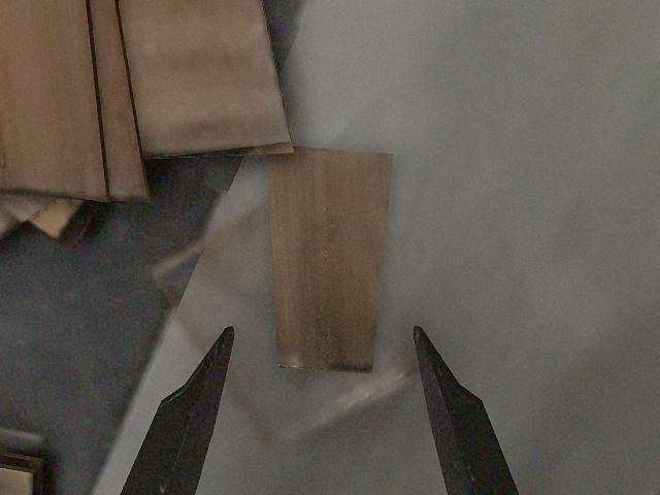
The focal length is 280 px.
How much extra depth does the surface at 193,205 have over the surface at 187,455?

By about 57mm.

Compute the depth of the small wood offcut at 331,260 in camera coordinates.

Depth: 141mm.

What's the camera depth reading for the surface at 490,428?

It's roughly 84mm from the lens.

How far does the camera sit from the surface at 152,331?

Maybe 154mm.

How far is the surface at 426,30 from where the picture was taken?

Somewhere near 123mm.

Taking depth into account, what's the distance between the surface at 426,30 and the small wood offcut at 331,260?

It comes to 111mm.

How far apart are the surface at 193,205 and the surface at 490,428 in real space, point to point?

Roughly 148mm in a straight line.

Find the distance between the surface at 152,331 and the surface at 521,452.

My estimate is 224mm.

